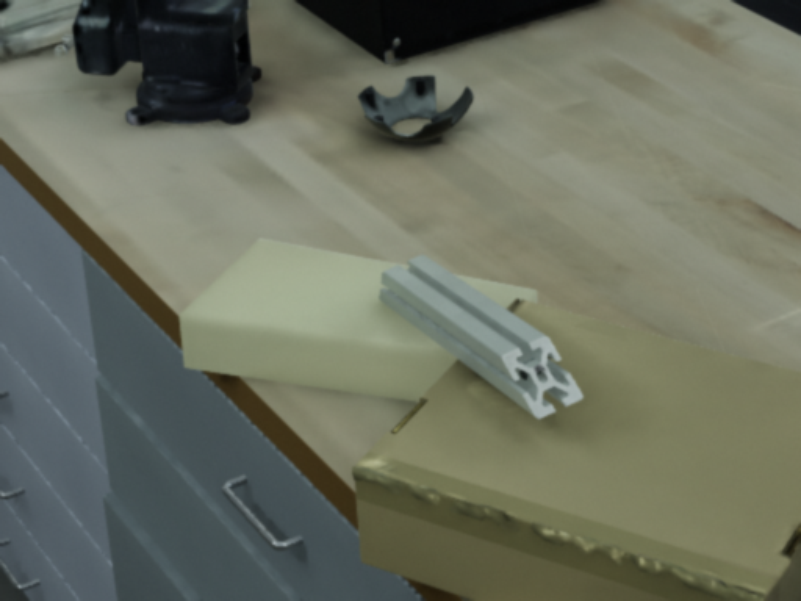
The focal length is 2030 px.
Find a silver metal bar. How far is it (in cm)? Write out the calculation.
Pixel: (474, 331)
Edges: (462, 361), (503, 307)
Size in pixels = √((503 − 462)² + (361 − 307)²) = 68 px
Real size ≈ 5.3 cm
Depth = focal length × real size ÷ size in pixels = 2030 × 5.3 ÷ 68 = 158.2 cm
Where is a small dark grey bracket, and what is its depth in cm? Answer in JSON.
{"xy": [377, 110], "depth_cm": 205.2}
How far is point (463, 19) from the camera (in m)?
2.19
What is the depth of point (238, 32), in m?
2.06
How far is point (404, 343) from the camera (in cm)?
161.0
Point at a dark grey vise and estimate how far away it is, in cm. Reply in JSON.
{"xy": [199, 35], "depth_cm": 205.4}
